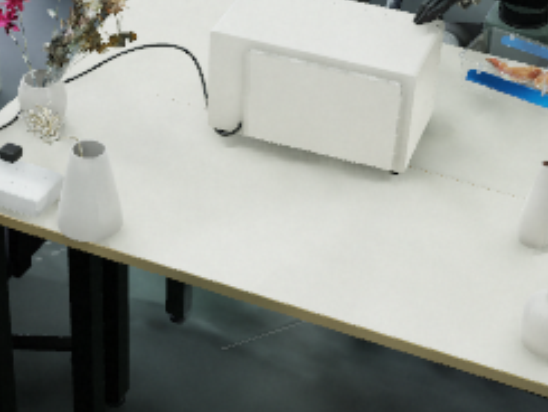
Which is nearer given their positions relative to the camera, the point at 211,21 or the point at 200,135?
the point at 200,135

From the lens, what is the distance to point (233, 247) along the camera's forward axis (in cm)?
189.8

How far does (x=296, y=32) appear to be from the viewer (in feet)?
6.61

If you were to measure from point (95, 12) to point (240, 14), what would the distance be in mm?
218

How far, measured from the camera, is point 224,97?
81.43 inches

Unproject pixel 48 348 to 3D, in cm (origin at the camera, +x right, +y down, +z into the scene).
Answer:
(-44.4, 27.9, 274.7)

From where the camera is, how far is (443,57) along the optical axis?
234.7cm

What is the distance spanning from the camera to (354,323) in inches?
70.30

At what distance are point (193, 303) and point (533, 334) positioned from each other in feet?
4.45

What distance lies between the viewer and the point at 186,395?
2.77m

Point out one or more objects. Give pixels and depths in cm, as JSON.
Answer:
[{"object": "white toaster oven", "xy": [260, 77], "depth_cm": 201.3}, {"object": "white power strip", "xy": [32, 182], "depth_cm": 193.9}, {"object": "slim white vase", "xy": [526, 227], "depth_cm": 191.2}, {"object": "colourful dried flower bouquet", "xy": [74, 34], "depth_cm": 203.6}, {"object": "clear food container", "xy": [479, 77], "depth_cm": 222.0}]

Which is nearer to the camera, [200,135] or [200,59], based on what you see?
[200,135]

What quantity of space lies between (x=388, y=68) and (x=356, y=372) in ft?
3.44

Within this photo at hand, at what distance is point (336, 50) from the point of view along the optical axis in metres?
1.98

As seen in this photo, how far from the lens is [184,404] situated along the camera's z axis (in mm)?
2751

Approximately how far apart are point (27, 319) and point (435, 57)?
1243 millimetres

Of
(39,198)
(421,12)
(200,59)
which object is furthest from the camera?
(200,59)

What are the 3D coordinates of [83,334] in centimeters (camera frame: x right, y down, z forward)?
(-34.0, 23.0, 249.7)
